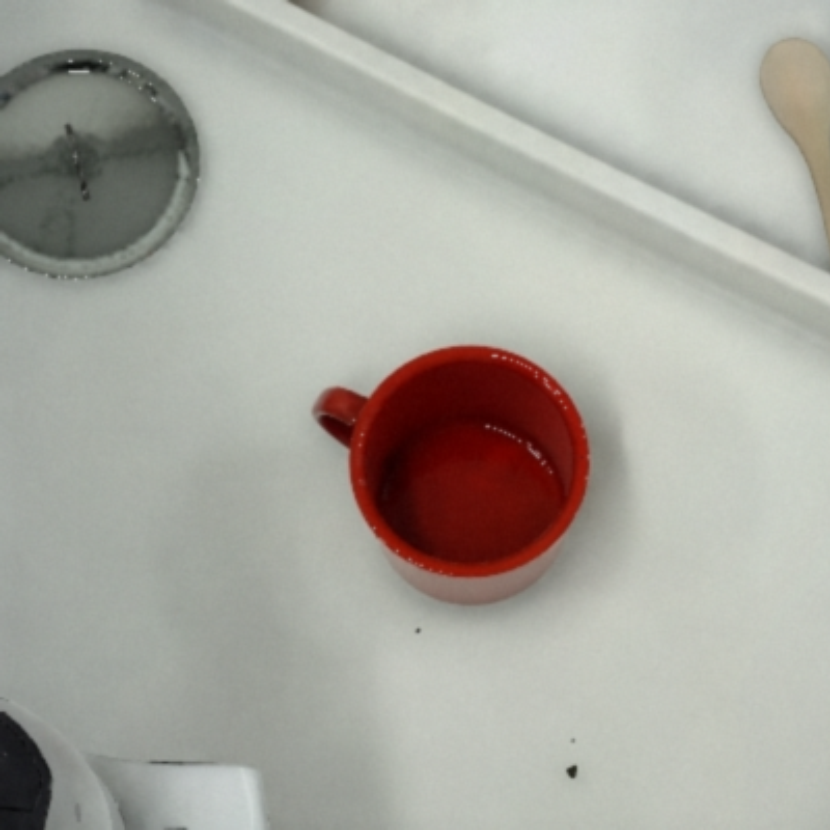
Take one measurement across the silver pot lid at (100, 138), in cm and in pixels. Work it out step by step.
Real size ≈ 9.9 cm
Edges: (100, 49), (100, 277)
Size in pixels = 277 - 49 = 228 px
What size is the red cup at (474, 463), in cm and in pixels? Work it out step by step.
Real size ≈ 9.2 cm
Edges: (365, 519), (578, 410)
Size in pixels = √((578 - 365)² + (519 - 410)²) = 239 px
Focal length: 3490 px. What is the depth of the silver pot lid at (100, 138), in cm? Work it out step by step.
Depth = focal length · real size / size in pixels = 3490 · 9.9 / 228 = 151.5 cm
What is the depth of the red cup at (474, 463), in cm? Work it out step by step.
Depth = focal length · real size / size in pixels = 3490 · 9.2 / 239 = 134.3 cm
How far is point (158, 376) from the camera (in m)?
1.419
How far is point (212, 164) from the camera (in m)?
1.444
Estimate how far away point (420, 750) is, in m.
1.383
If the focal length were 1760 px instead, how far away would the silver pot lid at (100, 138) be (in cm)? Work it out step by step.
Depth = focal length · real size / size in pixels = 1760 · 9.9 / 228 = 76.4 cm
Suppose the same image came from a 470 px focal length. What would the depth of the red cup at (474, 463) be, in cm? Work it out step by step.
Depth = focal length · real size / size in pixels = 470 · 9.2 / 239 = 18.1 cm
